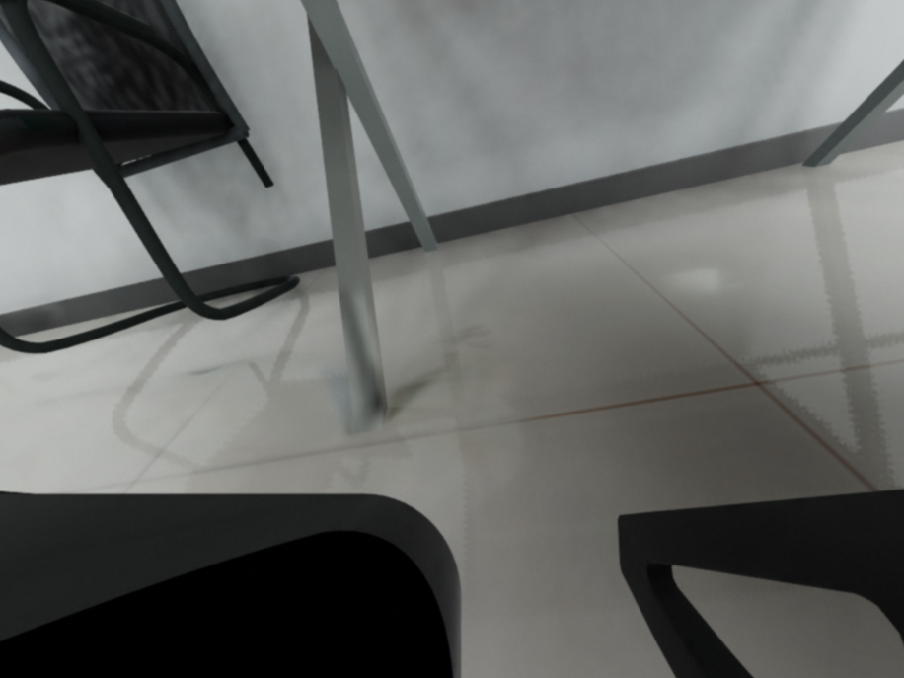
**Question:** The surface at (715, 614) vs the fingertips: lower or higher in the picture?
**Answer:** lower

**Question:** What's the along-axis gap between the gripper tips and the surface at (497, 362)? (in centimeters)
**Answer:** 40.1 cm

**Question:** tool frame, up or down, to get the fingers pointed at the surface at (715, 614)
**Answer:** down

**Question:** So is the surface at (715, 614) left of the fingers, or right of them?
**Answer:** right

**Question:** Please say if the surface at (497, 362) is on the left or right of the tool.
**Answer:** right

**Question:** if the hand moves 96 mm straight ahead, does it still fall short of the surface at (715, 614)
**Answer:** yes

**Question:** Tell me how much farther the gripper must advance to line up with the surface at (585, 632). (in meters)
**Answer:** 0.158 m

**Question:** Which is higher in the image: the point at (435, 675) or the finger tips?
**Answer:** the finger tips

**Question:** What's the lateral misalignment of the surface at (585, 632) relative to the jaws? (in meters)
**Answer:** 0.085 m to the right

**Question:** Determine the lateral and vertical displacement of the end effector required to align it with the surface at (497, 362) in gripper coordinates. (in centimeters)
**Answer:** 4.4 cm to the right, 8.7 cm up

